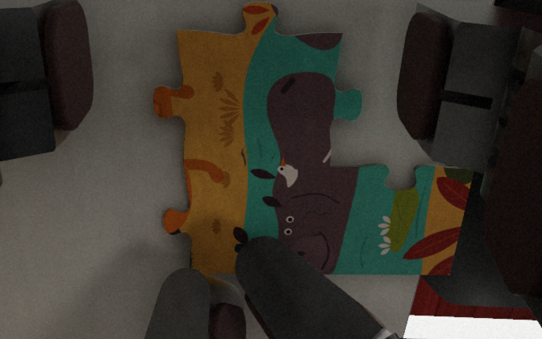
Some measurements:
What's the length of the vector from the spot at pixel x=20, y=120 to the spot at pixel x=359, y=243? I need it in mm. approx. 143 millimeters
Taking the spot at pixel x=535, y=300 as the reference, how far behind it is the spot at pixel x=431, y=258 in depth? I need it in mm. approx. 144 millimeters
Guess how far the spot at pixel x=20, y=120 is from the lens. I need it in mm. approx. 109 millimeters
distance from camera to the spot at pixel x=534, y=27? I need it in mm. approx. 93 millimeters
Estimate how far from the lens the spot at pixel x=134, y=228 is. I need it in mm. approx. 205 millimeters
Report the depth value at the spot at pixel x=322, y=268. I need it in mm. approx. 214 millimeters
What depth does the camera see the spot at pixel x=359, y=243 at? I need it in mm. approx. 209 millimeters
